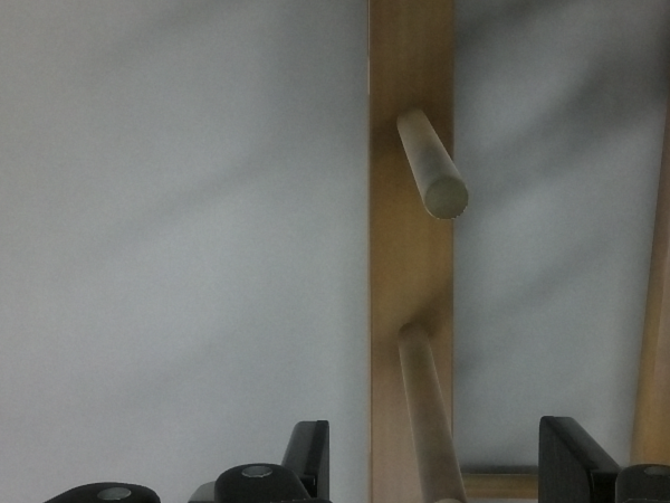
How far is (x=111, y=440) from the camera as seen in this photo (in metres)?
0.31

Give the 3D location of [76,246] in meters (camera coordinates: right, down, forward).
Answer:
(-0.089, -0.002, 0.291)

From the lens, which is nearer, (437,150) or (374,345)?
(437,150)

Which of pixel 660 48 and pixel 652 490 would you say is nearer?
pixel 652 490

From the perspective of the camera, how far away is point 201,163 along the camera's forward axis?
0.28 meters

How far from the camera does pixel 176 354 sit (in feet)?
0.99

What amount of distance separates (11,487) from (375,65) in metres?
0.22

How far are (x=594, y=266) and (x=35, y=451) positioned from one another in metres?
0.22

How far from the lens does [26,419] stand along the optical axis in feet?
1.02

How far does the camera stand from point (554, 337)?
293 millimetres

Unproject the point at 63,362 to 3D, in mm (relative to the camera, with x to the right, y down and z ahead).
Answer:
(-99, 40, 305)

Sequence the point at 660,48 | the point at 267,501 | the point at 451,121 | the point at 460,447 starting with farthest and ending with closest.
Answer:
1. the point at 460,447
2. the point at 660,48
3. the point at 451,121
4. the point at 267,501

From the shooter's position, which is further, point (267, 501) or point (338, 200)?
point (338, 200)

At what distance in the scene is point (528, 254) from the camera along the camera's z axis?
0.28 m

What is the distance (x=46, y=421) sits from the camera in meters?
0.31

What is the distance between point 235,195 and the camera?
0.28 m

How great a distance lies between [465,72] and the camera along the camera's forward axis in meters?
0.27

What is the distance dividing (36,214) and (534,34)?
177 millimetres

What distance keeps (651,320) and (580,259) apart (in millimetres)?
32

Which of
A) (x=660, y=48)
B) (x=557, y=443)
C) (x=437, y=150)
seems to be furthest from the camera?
(x=660, y=48)

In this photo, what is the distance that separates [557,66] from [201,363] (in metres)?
0.16

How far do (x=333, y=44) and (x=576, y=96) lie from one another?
0.266ft

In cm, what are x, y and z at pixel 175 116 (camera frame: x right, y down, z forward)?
(-5.2, -4.4, 27.6)
